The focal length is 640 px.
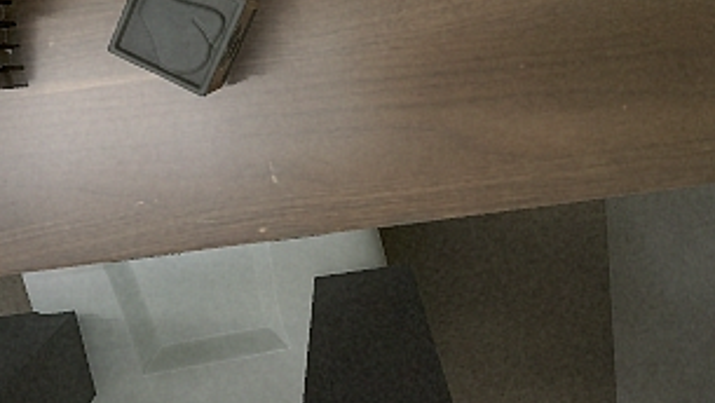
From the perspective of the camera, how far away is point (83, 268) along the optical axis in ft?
3.020

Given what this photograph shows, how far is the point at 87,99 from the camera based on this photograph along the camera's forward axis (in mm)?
366

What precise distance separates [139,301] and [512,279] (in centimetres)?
74.1

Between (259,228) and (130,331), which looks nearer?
(259,228)

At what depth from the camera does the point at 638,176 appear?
38.9 cm

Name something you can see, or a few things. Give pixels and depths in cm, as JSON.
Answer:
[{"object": "dark gray block", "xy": [216, 19], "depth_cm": 30.6}]

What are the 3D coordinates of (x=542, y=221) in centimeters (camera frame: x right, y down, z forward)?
(36.4, 3.6, 130.0)

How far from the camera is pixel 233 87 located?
0.367m

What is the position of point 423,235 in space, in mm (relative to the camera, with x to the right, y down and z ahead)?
(127, 65, 1300)

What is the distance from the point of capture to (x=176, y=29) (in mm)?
306

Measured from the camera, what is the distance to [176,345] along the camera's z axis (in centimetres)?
98.7

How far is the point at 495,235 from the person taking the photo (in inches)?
51.36

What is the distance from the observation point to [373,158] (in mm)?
381

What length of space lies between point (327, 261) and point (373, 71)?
1.926 ft

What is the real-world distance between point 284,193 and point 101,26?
5.64 inches

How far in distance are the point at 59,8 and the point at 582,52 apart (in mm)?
300
